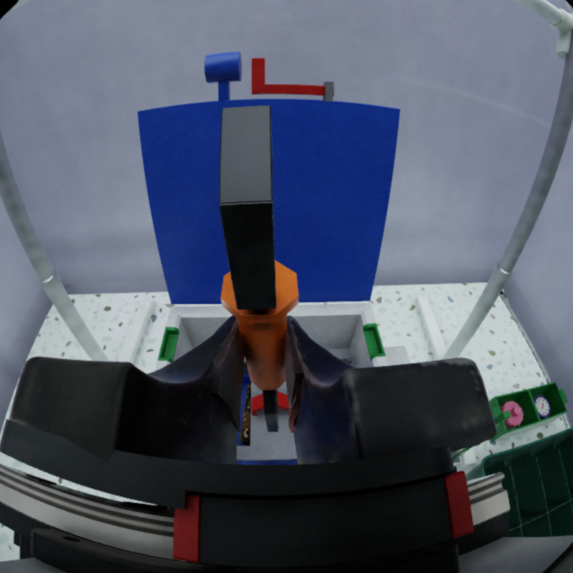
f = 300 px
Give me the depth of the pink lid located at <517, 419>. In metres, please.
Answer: 0.365 metres
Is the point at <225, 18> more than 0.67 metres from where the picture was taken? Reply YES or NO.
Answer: NO
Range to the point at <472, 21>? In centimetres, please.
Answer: 26.8 centimetres
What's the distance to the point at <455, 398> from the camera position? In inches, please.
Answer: 1.3 inches
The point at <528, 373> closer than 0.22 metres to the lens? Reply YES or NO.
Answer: NO
